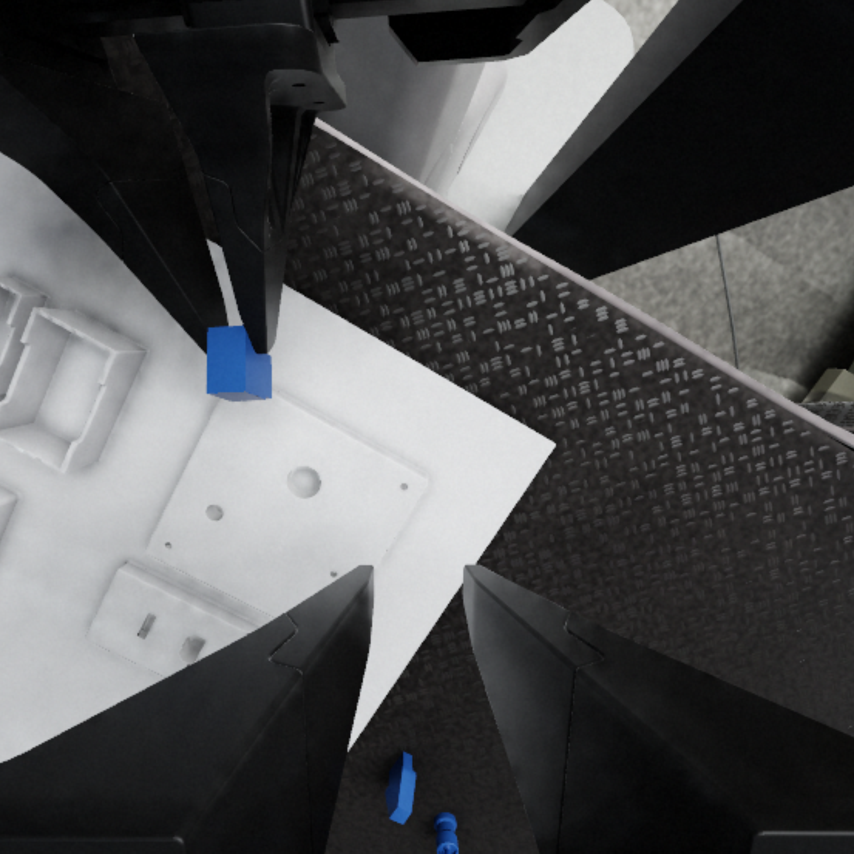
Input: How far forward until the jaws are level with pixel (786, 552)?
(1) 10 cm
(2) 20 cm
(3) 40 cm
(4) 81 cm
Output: 1
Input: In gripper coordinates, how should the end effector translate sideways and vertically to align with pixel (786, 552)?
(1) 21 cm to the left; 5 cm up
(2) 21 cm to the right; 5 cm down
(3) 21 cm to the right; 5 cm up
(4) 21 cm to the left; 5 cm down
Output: 2
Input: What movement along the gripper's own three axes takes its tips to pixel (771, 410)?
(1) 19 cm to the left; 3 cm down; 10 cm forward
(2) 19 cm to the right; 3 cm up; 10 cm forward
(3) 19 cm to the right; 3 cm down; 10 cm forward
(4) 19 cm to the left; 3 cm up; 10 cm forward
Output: 2
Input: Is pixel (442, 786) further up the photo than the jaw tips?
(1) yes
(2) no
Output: 2
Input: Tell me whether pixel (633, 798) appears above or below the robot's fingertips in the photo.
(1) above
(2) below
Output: 2
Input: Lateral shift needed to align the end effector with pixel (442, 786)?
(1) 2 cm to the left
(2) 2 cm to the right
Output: 2
